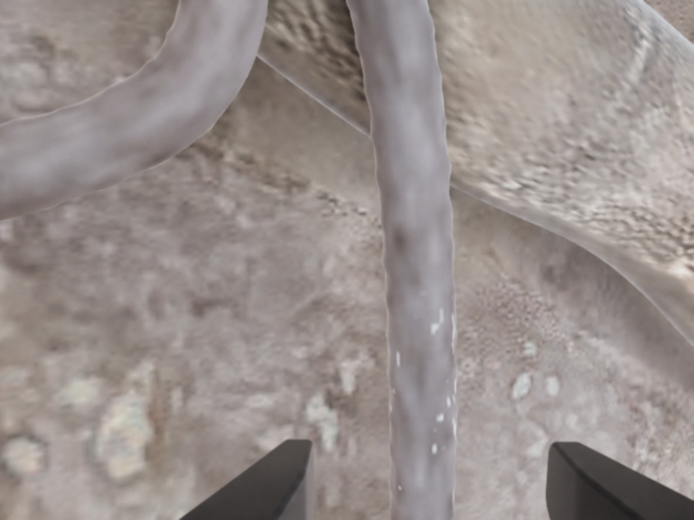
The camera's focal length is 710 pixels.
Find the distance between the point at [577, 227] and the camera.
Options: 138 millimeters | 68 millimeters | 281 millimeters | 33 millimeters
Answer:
138 millimeters
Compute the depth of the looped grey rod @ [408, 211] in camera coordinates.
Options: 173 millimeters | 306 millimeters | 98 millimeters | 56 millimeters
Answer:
98 millimeters
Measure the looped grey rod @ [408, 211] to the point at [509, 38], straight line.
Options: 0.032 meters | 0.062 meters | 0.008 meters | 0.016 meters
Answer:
0.032 meters
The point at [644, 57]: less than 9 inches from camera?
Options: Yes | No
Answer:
Yes
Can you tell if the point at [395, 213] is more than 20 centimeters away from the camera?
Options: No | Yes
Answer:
No
